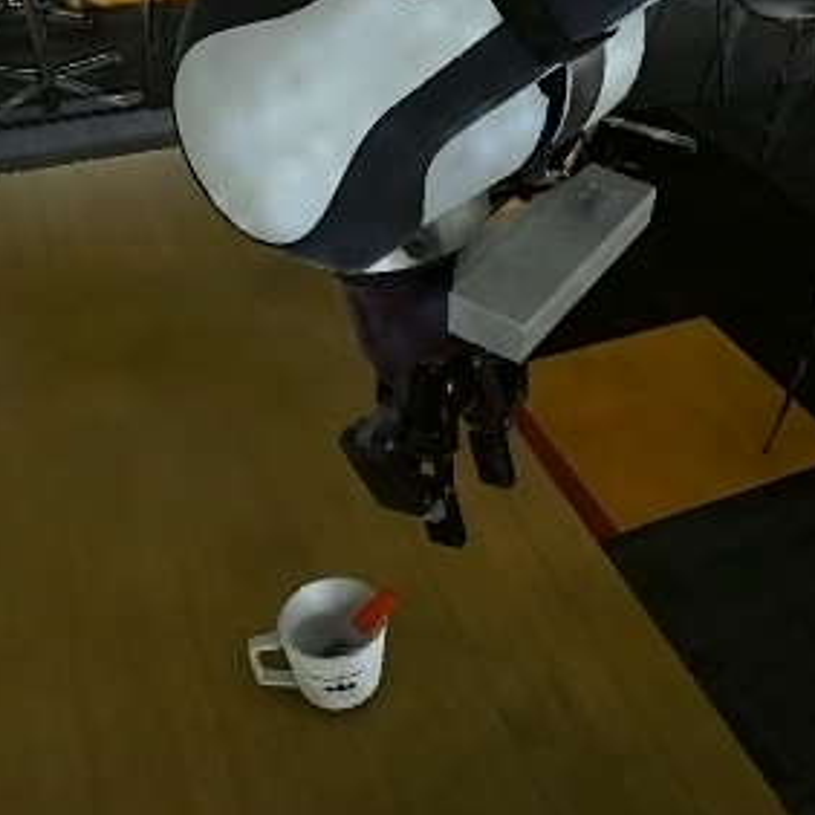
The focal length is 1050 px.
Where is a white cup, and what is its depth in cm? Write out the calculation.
Position in the image: (299, 614)
Opposite edges: (317, 580), (317, 705)
Apparent size = 705 - 580 = 125 px
Physical size: about 11.1 cm
Distance = focal length * physical size / apparent size = 1050 * 11.1 / 125 = 93.2 cm
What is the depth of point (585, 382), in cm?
258.6
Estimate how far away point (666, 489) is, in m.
2.298
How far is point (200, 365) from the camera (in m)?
1.354
